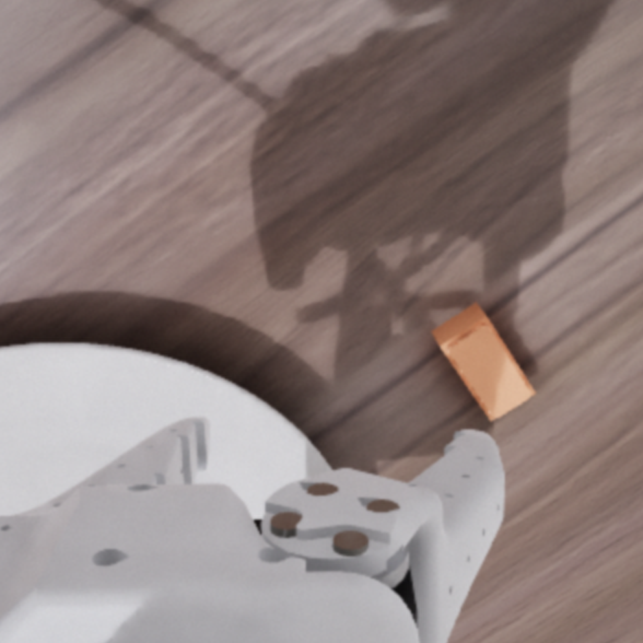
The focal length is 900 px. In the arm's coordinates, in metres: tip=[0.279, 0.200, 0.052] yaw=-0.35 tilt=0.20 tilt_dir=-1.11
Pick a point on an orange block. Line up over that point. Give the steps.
Orange block: pixel (494, 360)
Going straight down, the gripper lands at: (261, 328)
Error right in the picture: about 0.066 m
Error up in the picture: about -0.009 m
Picture right, in the arm's axes = (cos(yaw), sin(yaw)) = (cos(-0.35), sin(-0.35)) = (0.939, -0.343)
Picture up, in the arm's axes = (-sin(yaw), cos(yaw)) = (0.343, 0.939)
Move = error right * picture right + error up * picture up = 0.066 * (0.939, -0.343) + (-0.009) * (0.343, 0.939) = (0.059, -0.031) m
New position = tip + move = (0.279, 0.200) + (0.059, -0.031) = (0.338, 0.169) m
Distance to move = sqrt(0.059^2 + (-0.031)^2) = 0.067 m
Lined up before the move (within 0.02 m)? 0.067 >= 0.02, so no
